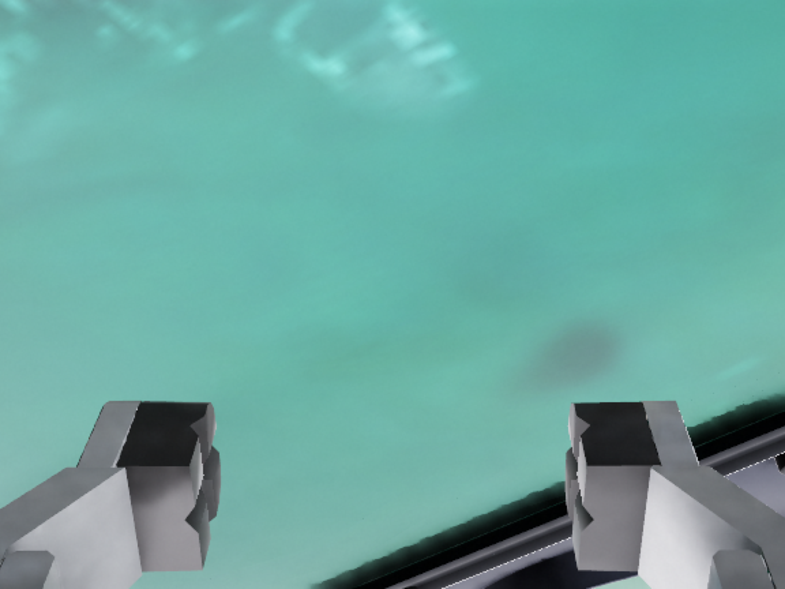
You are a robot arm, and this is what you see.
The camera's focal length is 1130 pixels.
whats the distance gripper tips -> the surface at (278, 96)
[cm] roughly 11.8cm
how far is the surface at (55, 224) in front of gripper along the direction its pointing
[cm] roughly 11.9cm
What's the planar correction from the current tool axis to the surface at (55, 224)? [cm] 8.7cm left, 2.3cm down
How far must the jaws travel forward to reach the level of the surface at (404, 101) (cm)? roughly 12.1cm
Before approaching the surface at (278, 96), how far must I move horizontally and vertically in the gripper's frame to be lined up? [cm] 2.9cm left, 1.2cm up
